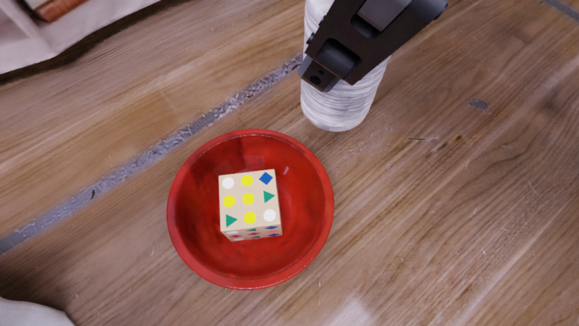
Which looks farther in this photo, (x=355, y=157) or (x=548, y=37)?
(x=548, y=37)

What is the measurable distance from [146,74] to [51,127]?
0.445 ft

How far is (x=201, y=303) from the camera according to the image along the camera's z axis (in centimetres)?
31.5

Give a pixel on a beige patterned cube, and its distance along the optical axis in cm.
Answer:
(250, 204), 29.5 cm

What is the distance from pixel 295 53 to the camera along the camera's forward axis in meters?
0.458

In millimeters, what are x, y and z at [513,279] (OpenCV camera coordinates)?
(240, 125, 331)

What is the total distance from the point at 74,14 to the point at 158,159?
0.222m

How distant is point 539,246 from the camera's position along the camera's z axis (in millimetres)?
346

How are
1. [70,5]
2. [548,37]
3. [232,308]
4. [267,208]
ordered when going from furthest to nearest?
[548,37] > [70,5] > [232,308] > [267,208]

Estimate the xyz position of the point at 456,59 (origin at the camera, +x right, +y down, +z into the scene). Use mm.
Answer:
(247, -153, 459)

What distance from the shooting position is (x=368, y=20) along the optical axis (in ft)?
0.297

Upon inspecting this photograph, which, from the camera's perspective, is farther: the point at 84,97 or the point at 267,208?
the point at 84,97

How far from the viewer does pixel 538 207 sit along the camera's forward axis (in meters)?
0.365

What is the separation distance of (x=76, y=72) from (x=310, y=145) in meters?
0.345

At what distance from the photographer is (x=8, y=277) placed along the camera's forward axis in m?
0.322

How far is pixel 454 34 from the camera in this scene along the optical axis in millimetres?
480

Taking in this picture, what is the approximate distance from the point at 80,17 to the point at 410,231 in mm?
496

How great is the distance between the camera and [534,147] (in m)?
0.399
